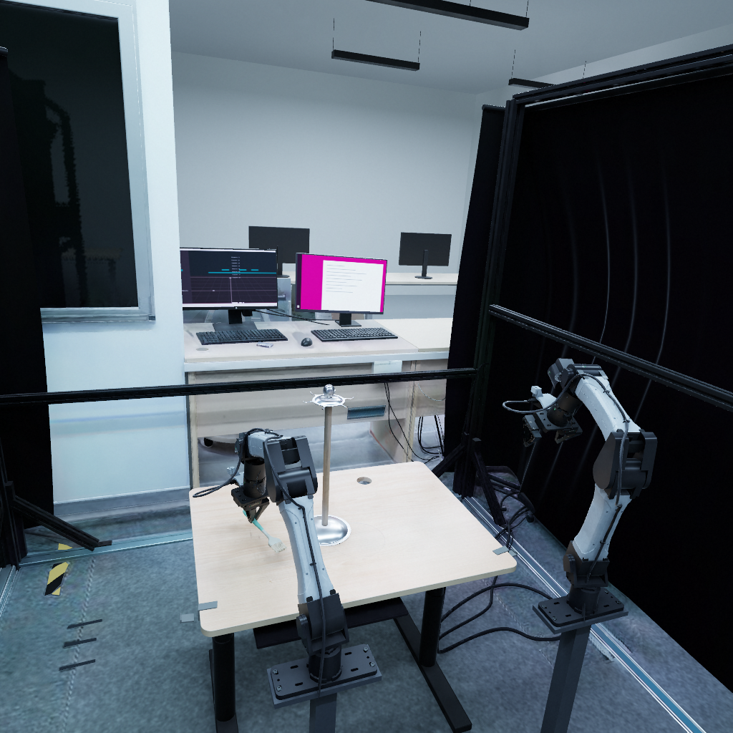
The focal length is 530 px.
Query: How much distance separates the camera from the spot at pixel (306, 416)? No need to be exact. Spell it out.
Result: two hundred seventy-five centimetres
Query: Tell me the distance from the viewpoint to the spot at pixel (550, 234). No need to be exact. Spell it out.
Result: two hundred fifty-two centimetres
Query: Find the distance between the silver metal kitchenware near (341, 529) and the camera. No need to be exact. Spell it out.
Result: one hundred forty-seven centimetres
Query: What depth does the camera see the spot at pixel (82, 533) at? No need to be exact. Spell it out.
Result: two hundred nineteen centimetres
Query: For this image, determine the depth of the spot at pixel (61, 421). No need to be exact. Spell it out.
Result: two hundred thirty-five centimetres
